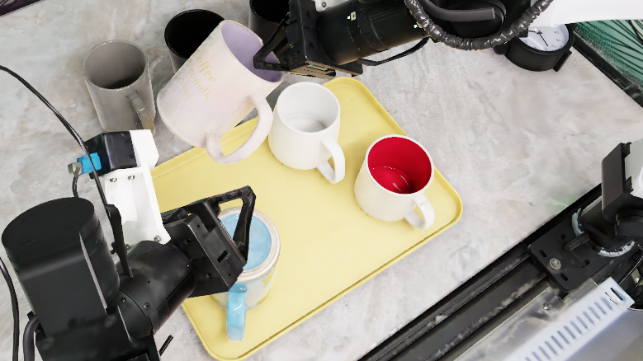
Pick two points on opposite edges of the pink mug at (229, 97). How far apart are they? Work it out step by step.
Physical size ≈ 11.4 cm
Edges: (187, 60), (269, 131)
Apparent size = sqrt((269 - 187)^2 + (131 - 60)^2) = 108 px
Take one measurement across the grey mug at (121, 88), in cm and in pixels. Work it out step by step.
Physical size ≈ 7.6 cm
Edges: (90, 93), (150, 84)
Apparent size = sqrt((150 - 90)^2 + (93 - 84)^2) = 61 px
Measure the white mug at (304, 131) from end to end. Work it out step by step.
Physical size ≈ 11.4 cm
Edges: (300, 82), (308, 168)
Apparent size = sqrt((308 - 300)^2 + (168 - 82)^2) = 86 px
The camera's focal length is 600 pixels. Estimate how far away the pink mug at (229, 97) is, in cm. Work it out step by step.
Depth = focal length * physical size / apparent size = 600 * 11.4 / 108 = 63.3 cm
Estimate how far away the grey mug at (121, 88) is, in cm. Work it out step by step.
Depth = focal length * physical size / apparent size = 600 * 7.6 / 61 = 74.8 cm
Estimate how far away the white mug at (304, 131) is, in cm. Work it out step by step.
Depth = focal length * physical size / apparent size = 600 * 11.4 / 86 = 79.5 cm
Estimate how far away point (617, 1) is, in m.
0.450
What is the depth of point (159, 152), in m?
0.811
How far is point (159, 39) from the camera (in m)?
0.914
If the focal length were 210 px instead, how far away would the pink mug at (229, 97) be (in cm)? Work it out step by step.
Depth = focal length * physical size / apparent size = 210 * 11.4 / 108 = 22.2 cm
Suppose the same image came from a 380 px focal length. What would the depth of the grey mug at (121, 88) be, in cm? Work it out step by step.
Depth = focal length * physical size / apparent size = 380 * 7.6 / 61 = 47.3 cm
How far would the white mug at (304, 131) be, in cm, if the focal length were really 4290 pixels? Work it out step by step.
Depth = focal length * physical size / apparent size = 4290 * 11.4 / 86 = 568.7 cm
